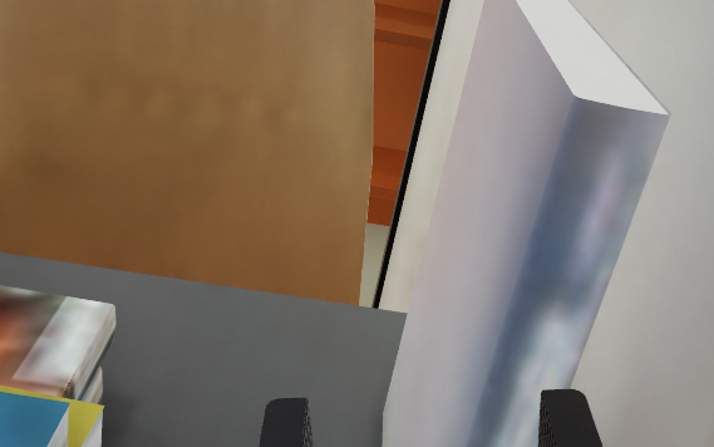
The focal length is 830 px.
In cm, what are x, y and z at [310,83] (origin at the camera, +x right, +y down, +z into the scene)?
(-5.0, -15.1, 89.3)

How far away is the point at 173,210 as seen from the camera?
36.92 inches

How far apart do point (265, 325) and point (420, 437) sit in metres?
0.201

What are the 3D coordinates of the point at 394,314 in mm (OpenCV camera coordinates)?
(23, 56, 509)

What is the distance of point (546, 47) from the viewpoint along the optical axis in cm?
21.0

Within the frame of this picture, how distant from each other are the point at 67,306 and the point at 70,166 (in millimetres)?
559

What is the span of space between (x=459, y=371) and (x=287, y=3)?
2.283 ft

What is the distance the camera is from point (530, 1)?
0.264 metres

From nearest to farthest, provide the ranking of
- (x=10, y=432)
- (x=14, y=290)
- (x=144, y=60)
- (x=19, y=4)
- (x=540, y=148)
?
(x=540, y=148)
(x=10, y=432)
(x=14, y=290)
(x=19, y=4)
(x=144, y=60)

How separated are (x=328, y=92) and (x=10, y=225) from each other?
1.208 ft

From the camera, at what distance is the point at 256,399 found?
0.416 meters

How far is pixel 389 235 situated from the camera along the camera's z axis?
4.211 ft

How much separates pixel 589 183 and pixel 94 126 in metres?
0.788

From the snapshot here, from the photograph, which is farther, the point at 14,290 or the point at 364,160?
the point at 364,160

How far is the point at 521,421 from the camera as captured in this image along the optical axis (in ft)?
0.682

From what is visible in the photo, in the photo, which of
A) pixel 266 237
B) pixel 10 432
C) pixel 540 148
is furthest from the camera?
pixel 266 237

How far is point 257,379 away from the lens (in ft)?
1.411

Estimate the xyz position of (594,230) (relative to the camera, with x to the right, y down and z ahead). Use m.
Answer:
(0.053, 0.002, 0.183)

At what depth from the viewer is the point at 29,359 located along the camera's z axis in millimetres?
336

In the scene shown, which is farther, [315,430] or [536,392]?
[315,430]

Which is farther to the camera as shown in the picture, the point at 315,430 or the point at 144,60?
the point at 144,60

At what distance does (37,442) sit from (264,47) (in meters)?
0.702

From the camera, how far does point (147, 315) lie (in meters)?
0.463
